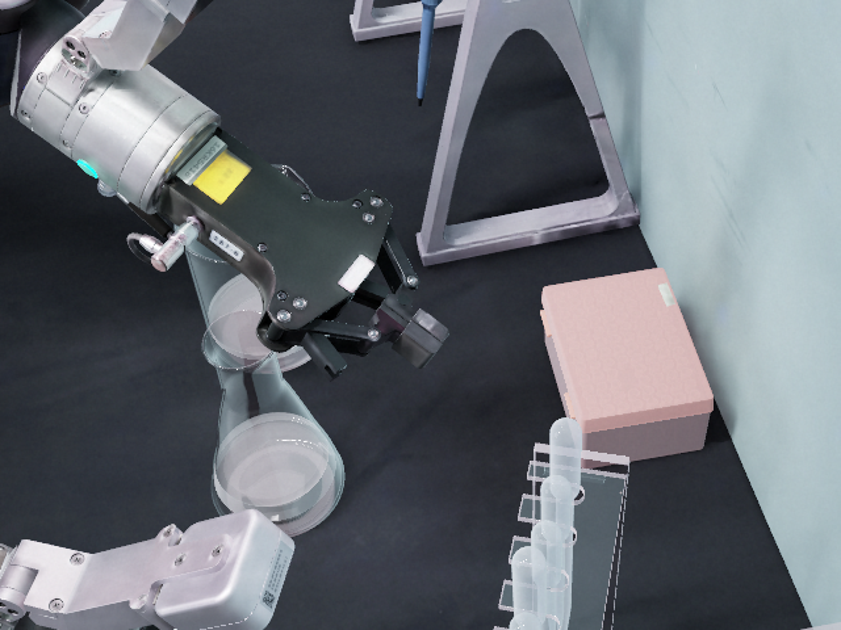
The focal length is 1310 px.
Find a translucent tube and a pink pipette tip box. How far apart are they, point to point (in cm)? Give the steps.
Translucent tube: pixel (565, 432), depth ≈ 57.4 cm
Pink pipette tip box: pixel (619, 402), depth ≈ 80.6 cm
Offset across the image ≈ 5.9 cm
Depth offset = 80.6 − 57.4 = 23.2 cm
Straight-line distance = √(offset across the image² + depth offset²) = √(5.9² + 23.2²) = 23.9 cm
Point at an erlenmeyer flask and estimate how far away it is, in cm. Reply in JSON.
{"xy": [264, 444], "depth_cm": 77.0}
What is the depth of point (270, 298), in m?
0.592
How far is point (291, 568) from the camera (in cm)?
80.8
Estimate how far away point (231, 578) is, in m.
0.474
